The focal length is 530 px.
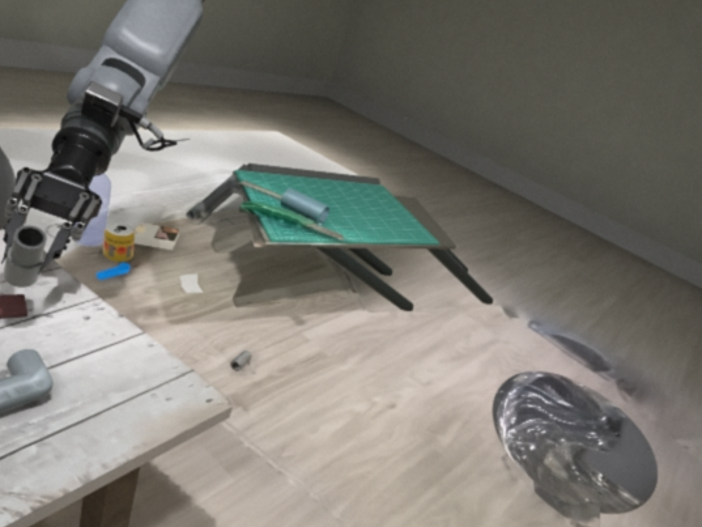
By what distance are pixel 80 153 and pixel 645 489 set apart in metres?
1.02

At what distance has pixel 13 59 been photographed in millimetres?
2000

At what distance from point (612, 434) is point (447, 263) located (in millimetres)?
532

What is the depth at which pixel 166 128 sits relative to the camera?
1967 millimetres

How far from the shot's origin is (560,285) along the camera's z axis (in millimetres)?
1871

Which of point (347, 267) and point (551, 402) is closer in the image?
point (551, 402)

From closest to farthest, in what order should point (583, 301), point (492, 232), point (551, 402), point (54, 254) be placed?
1. point (54, 254)
2. point (551, 402)
3. point (583, 301)
4. point (492, 232)

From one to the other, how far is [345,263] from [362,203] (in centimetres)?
19.4

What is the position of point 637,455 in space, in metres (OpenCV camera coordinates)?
(0.520, 0.349, 0.945)

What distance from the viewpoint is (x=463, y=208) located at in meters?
2.30

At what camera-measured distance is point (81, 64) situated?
2.20 m

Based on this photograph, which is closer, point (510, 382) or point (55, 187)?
point (55, 187)

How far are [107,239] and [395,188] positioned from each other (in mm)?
1349

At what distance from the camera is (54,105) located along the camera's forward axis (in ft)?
5.94

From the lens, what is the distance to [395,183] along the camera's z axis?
2297 millimetres

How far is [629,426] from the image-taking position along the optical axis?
1024 mm

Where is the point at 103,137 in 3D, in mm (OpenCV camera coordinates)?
(-319, -162, 695)

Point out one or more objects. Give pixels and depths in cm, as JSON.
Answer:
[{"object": "gray pipe elbow", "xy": [24, 374], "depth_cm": 50.5}, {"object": "yellow drink can", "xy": [115, 238], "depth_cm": 109.9}, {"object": "gray pipe fitting", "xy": [22, 251], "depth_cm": 54.7}]
